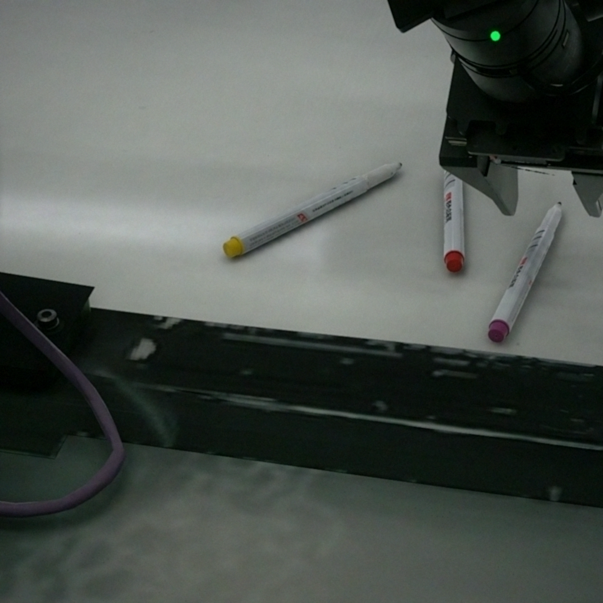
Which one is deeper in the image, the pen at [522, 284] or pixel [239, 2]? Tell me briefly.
Of pixel [239, 2] and the pen at [522, 284], the one farther from the camera is pixel [239, 2].
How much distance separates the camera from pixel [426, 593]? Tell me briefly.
Seen from the camera, pixel [426, 593] lies at a depth of 82.5 centimetres.
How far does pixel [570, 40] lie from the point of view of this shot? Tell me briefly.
The z-distance from the camera to pixel [570, 40] is 90.4 centimetres.
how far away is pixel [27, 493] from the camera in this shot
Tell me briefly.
Measured from the camera, pixel [27, 493] is 89.0 centimetres away.
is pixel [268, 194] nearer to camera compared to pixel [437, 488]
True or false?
False
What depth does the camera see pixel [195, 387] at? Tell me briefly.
From the viewpoint of this photo, pixel [195, 387] is 95.4 centimetres away.
